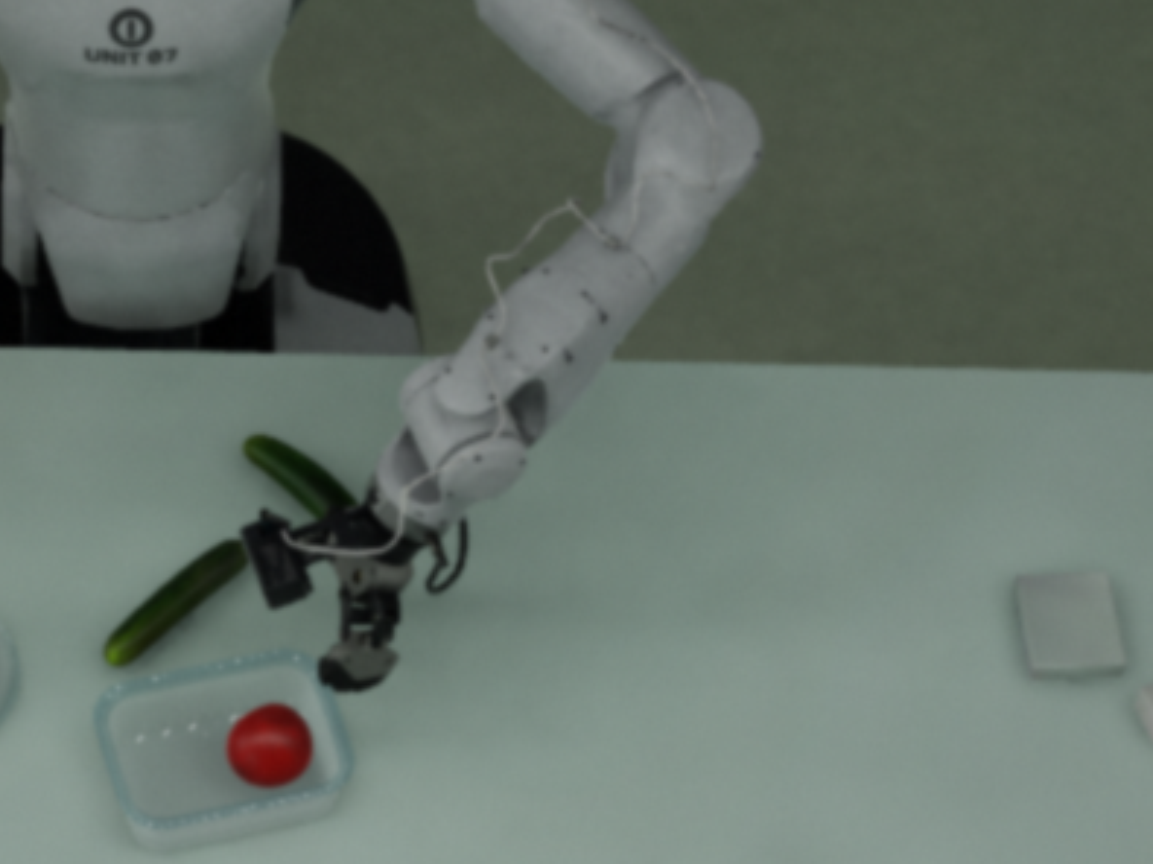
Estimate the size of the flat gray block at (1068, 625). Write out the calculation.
Physical size ≈ 8.4 cm
Endpoints: (1019, 630), (1117, 622)
Size in pixels = √((1117 - 1019)² + (630 - 622)²) = 98 px
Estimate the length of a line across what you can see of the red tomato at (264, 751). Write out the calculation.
Physical size ≈ 7.0 cm
Endpoints: (239, 777), (300, 716)
Size in pixels = √((300 - 239)² + (777 - 716)²) = 86 px
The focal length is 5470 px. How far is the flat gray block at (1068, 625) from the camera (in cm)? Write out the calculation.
Distance from the camera = focal length · physical size / size in pixels = 5470 · 8.4 / 98 = 468.9 cm
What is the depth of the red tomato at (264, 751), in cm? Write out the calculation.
Distance from the camera = focal length · physical size / size in pixels = 5470 · 7.0 / 86 = 445.2 cm
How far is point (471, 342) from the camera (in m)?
4.244
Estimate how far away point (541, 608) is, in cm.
460.5
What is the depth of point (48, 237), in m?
4.678
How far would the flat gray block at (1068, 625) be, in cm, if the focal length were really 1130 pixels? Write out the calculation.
Distance from the camera = focal length · physical size / size in pixels = 1130 · 8.4 / 98 = 96.9 cm
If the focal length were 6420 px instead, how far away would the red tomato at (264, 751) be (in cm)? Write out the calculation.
Distance from the camera = focal length · physical size / size in pixels = 6420 · 7.0 / 86 = 522.6 cm
